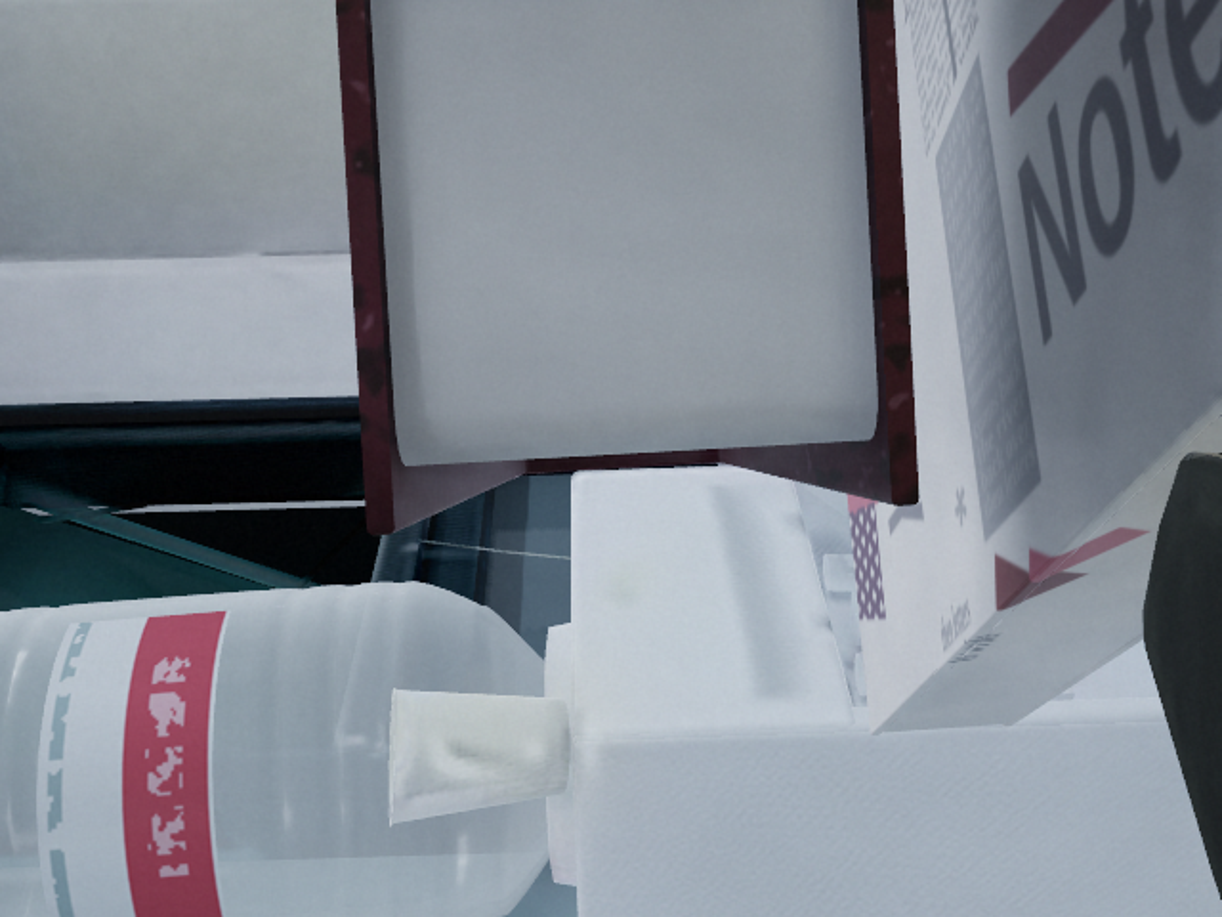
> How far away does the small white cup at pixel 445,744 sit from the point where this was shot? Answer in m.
In camera coordinates, the small white cup at pixel 445,744 has a depth of 0.753 metres.
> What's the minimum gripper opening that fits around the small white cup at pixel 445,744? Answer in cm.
To grasp the small white cup at pixel 445,744, the gripper must open about 6.5 centimetres.
